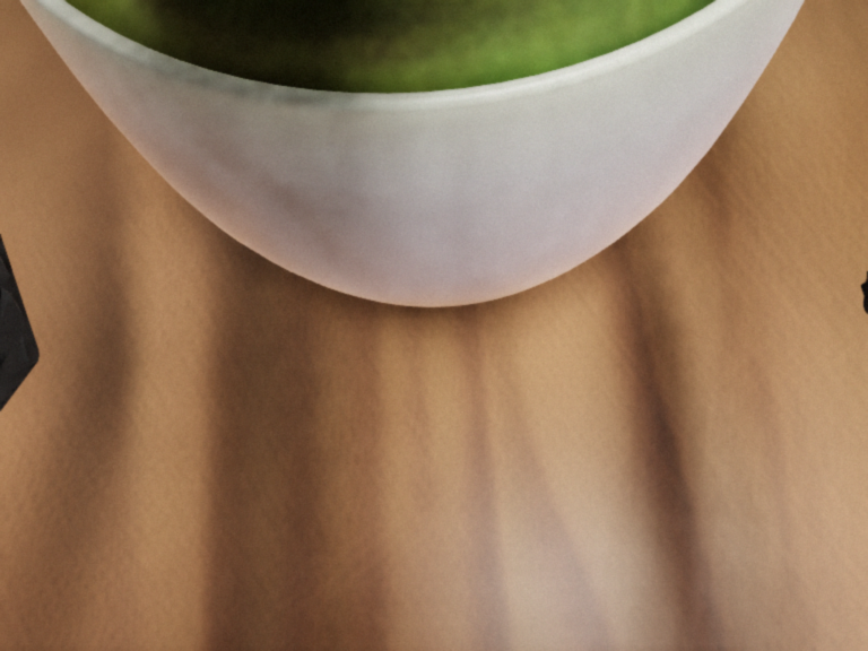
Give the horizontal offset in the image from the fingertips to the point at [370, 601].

left 0.011 m

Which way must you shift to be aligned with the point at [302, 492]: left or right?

left

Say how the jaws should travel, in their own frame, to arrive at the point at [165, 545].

left 0.045 m, down 0.069 m, forward 0.027 m

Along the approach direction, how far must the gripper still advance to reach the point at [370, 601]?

around 0.020 m

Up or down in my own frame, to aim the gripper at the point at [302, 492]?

down

